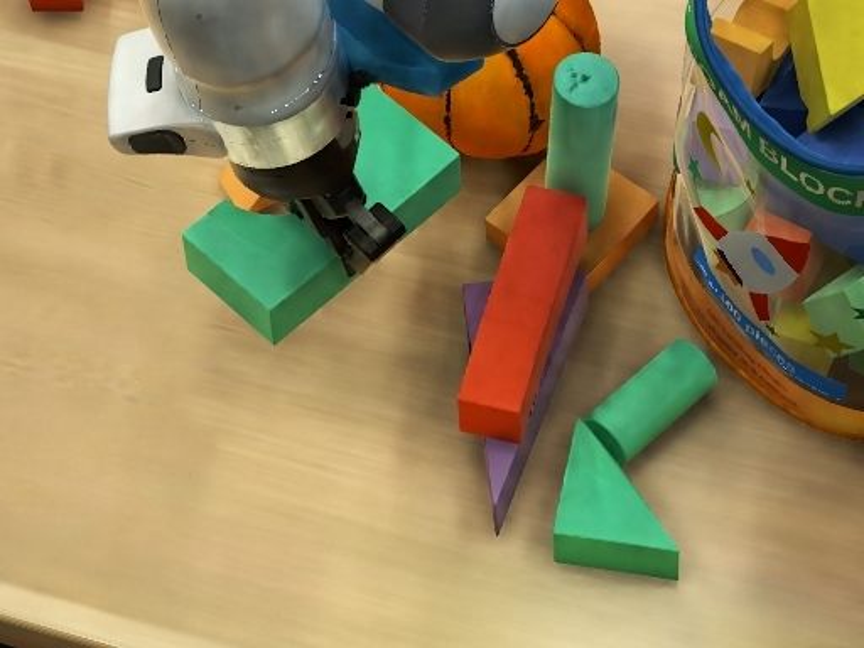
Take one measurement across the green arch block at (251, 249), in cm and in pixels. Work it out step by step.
True size ≈ 8.3 cm
Endpoints: (212, 209), (313, 313)
Size in the image = √((313 − 212)² + (313 − 209)²) = 145 px
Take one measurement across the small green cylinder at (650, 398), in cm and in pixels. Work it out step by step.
True size ≈ 3.4 cm
Endpoints: (632, 377), (671, 421)
Size in the image = √((671 − 632)² + (421 − 377)²) = 59 px
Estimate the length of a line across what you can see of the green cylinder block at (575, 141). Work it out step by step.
True size ≈ 3.7 cm
Endpoints: (548, 139), (612, 145)
Size in the image = √((612 − 548)² + (145 − 139)²) = 64 px
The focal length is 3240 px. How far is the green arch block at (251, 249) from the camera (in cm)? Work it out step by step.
Distance from the camera = focal length × true size / size in the image = 3240 × 8.3 / 145 = 185.5 cm
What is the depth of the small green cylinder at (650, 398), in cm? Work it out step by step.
Distance from the camera = focal length × true size / size in the image = 3240 × 3.4 / 59 = 186.7 cm
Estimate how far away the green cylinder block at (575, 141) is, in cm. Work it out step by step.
Distance from the camera = focal length × true size / size in the image = 3240 × 3.7 / 64 = 187.3 cm
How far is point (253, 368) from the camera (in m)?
1.924
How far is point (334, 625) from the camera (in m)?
1.830
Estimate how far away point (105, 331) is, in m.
1.943
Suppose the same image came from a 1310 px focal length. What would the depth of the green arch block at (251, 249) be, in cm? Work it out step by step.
Distance from the camera = focal length × true size / size in the image = 1310 × 8.3 / 145 = 75.0 cm
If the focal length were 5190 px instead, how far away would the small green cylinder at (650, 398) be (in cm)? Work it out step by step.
Distance from the camera = focal length × true size / size in the image = 5190 × 3.4 / 59 = 299.1 cm
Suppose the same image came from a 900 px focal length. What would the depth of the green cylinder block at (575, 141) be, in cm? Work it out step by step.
Distance from the camera = focal length × true size / size in the image = 900 × 3.7 / 64 = 52.0 cm
